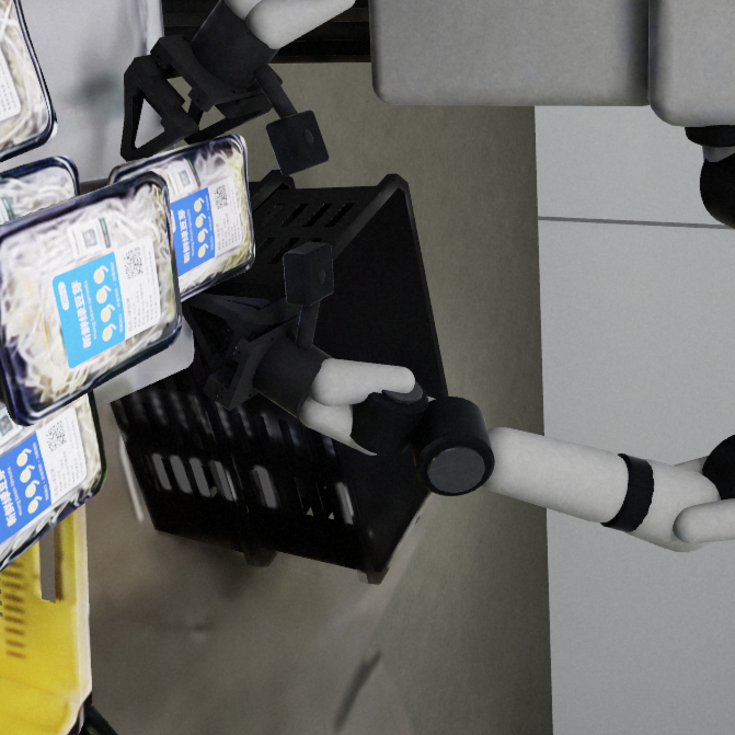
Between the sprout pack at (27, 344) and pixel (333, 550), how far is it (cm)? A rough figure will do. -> Estimated: 150 cm.
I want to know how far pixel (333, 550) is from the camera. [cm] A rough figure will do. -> About 220 cm from the camera.
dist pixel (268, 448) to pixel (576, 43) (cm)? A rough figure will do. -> roughly 131 cm
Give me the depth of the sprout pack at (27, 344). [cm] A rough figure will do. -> I'd estimate 75 cm.
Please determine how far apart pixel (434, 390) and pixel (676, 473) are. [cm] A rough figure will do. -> That's roughly 129 cm.
